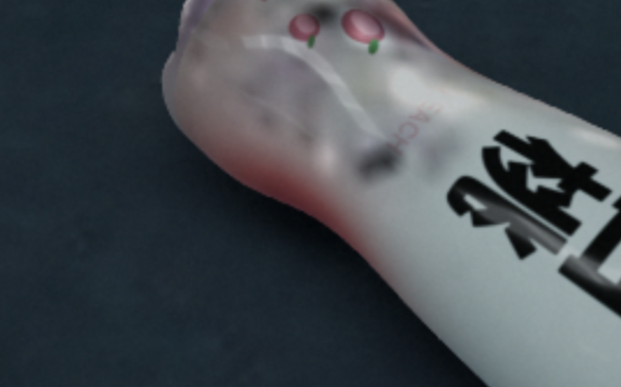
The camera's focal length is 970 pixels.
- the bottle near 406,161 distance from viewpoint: 9 in
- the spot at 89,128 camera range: 12 in
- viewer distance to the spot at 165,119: 12 in
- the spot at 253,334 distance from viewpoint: 11 in
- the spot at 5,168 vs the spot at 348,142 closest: The spot at 348,142
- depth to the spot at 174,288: 11 in
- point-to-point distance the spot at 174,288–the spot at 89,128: 3 in
